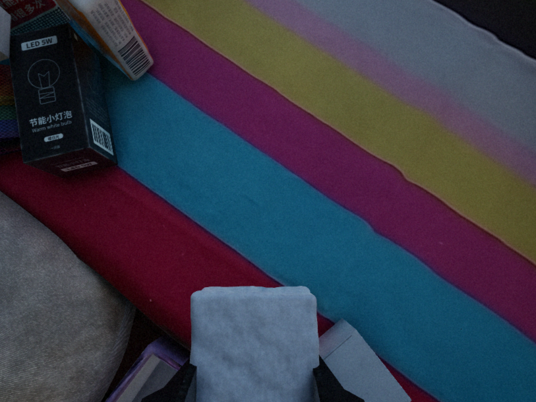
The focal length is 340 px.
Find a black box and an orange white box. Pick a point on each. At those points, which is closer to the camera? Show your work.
Black box: at (49, 86), depth ≈ 20.2 cm
Orange white box: at (99, 2), depth ≈ 17.7 cm
Compare the depths: 17.7 < 20.2
Answer: orange white box
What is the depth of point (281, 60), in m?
0.245
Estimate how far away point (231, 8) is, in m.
0.253
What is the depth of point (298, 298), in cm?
12.5
